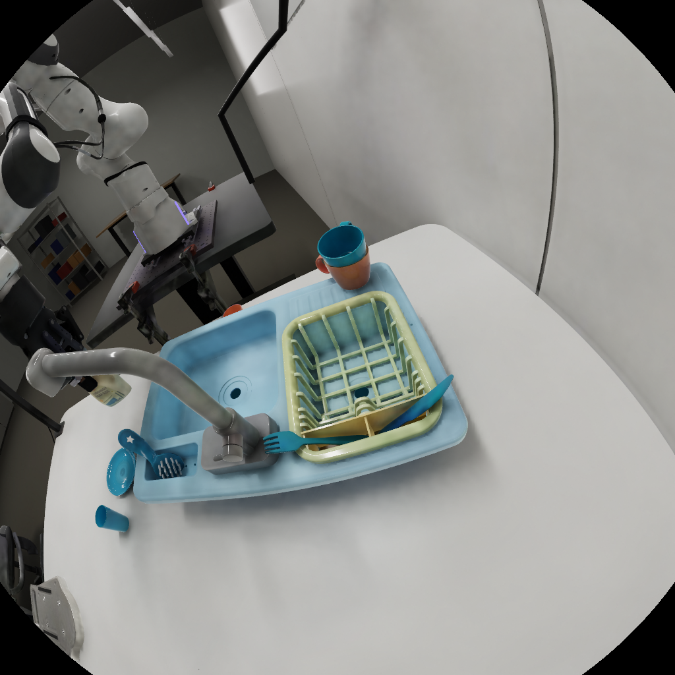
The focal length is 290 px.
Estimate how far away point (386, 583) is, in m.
0.218
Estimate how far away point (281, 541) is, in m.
0.276
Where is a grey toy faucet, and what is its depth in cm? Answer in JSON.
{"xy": [234, 446], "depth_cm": 21.2}
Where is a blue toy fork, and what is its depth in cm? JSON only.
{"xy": [296, 442], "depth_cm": 24.0}
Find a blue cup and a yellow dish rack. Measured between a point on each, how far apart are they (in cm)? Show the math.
Blue cup: pixel (343, 246), depth ≈ 36.4 cm
Yellow dish rack: pixel (368, 425), depth ≈ 24.0 cm
Difference across the image ≈ 19.6 cm
Depth difference = 36.4 - 24.0 = 12.4 cm
Distance = sqrt(difference across the image^2 + depth difference^2) = sqrt(19.6^2 + 12.4^2) = 23.2 cm
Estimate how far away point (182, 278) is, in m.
0.564
